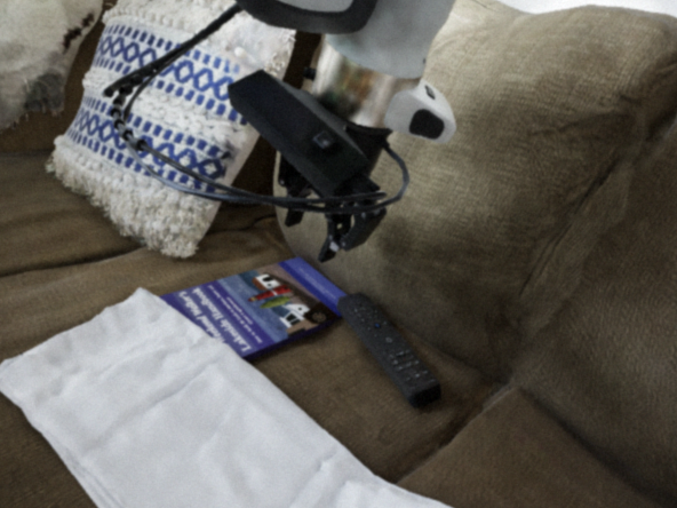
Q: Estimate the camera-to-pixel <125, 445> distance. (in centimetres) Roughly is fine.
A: around 38 centimeters
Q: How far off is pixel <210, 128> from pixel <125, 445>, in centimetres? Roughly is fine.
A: around 45 centimeters
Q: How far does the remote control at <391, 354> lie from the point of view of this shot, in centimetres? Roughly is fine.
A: around 51 centimeters
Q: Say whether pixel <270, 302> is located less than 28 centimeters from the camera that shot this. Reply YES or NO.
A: NO
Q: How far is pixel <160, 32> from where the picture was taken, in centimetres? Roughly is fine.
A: around 71 centimeters
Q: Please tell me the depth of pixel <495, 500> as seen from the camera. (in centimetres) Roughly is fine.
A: around 40 centimeters
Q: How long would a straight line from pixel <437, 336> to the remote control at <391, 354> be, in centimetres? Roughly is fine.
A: around 9 centimeters
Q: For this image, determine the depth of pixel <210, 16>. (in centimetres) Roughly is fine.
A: around 68 centimeters
